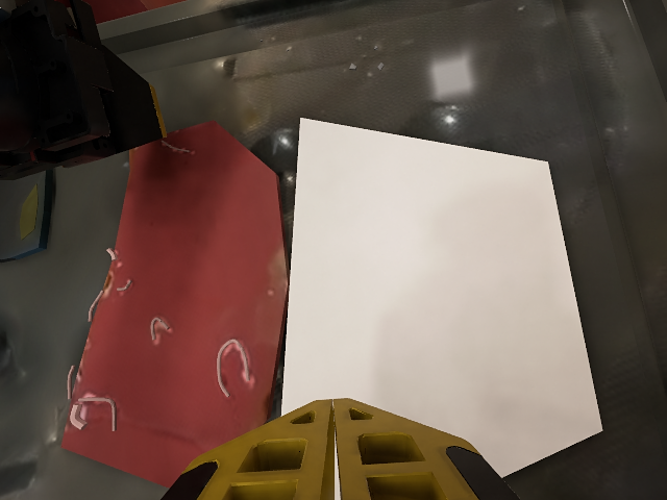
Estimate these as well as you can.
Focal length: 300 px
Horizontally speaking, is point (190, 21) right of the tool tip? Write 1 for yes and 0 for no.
0
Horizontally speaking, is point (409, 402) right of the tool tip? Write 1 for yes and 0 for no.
1
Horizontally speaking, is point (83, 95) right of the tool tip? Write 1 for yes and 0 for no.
0
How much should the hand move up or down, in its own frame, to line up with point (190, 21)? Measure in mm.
For the arm to point straight at point (190, 21), its up/down shift in the gripper's frame is 192 mm up.
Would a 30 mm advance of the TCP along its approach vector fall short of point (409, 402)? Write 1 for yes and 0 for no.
1
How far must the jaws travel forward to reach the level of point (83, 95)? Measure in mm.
About 84 mm, forward only.
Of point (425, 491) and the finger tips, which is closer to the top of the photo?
The finger tips are nearer the top of the photo than point (425, 491).
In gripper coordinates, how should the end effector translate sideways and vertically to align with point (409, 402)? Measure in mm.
Go 42 mm to the right and 56 mm down.
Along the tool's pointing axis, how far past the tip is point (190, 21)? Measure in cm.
26.4 cm in the pointing direction.
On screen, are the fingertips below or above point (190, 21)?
The fingertips appear below point (190, 21) in the picture.
